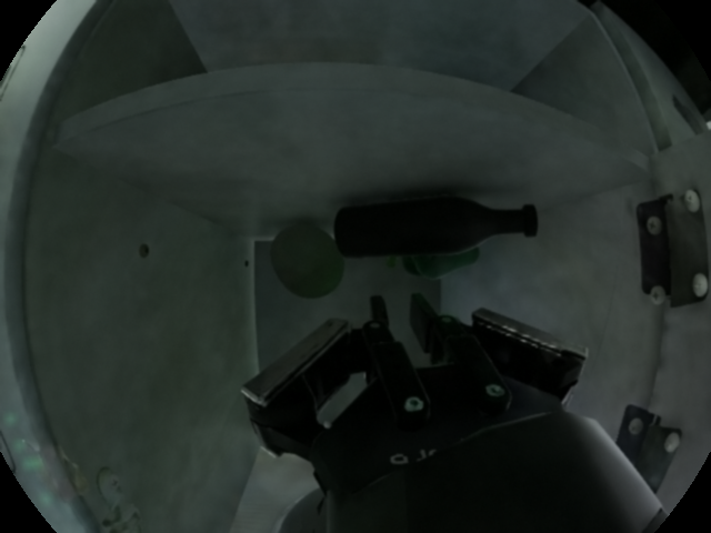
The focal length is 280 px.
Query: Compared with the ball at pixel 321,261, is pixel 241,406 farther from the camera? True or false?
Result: true
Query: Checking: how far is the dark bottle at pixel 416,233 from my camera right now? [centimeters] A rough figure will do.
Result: I'd estimate 13 cm.
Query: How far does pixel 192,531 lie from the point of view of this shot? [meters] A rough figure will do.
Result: About 0.09 m from the camera.
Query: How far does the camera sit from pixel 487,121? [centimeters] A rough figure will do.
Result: It's about 6 cm away.
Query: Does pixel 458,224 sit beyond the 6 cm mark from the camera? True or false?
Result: true
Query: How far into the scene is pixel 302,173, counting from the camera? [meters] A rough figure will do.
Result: Roughly 0.11 m.
